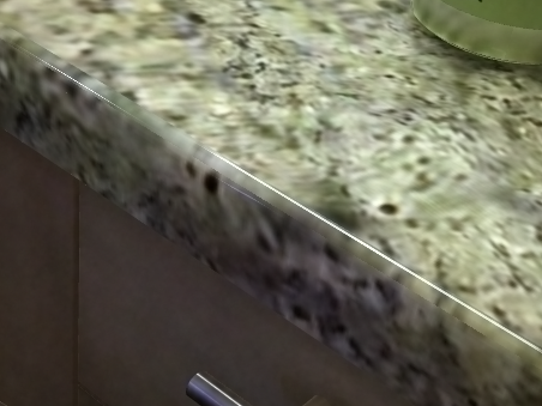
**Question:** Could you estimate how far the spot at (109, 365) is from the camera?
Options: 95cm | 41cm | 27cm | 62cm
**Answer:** 41cm

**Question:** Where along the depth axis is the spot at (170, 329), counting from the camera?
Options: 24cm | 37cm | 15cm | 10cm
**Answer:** 37cm

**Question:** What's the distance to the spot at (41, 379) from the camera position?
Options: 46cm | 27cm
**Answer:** 46cm

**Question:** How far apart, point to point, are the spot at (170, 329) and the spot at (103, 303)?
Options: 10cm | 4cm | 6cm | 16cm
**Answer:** 4cm

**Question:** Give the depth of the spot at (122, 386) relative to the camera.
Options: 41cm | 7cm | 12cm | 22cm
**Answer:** 41cm

